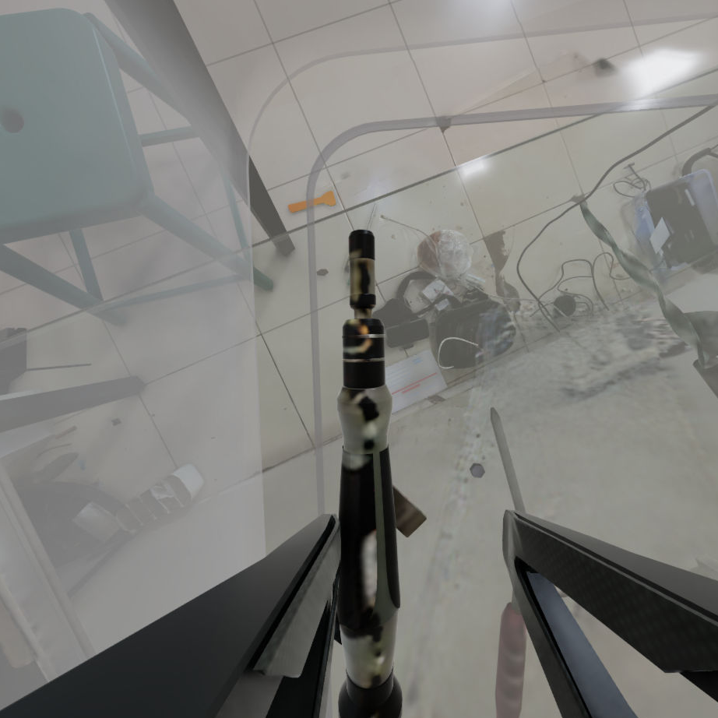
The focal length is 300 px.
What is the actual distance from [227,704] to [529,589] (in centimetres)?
7.4

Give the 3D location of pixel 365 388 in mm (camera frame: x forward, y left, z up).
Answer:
(82, -3, -7)

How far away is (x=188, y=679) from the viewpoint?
2.8 centimetres

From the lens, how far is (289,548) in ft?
0.19

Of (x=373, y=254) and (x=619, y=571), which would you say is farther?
(x=373, y=254)

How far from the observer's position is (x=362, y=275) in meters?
0.08

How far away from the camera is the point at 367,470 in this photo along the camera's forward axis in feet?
0.27

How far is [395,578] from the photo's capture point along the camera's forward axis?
0.09 meters

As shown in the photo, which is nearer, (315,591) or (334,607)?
(315,591)

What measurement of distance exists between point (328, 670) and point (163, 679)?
5.2 centimetres

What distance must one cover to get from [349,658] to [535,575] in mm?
57

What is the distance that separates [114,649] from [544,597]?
0.08 metres

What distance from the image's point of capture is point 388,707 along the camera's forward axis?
3.51 inches

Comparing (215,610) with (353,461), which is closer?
(215,610)

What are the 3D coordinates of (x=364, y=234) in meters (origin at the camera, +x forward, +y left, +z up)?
(0.081, -0.003, 0.036)

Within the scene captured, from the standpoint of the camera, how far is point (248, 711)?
31mm

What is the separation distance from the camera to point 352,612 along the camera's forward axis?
0.277 ft
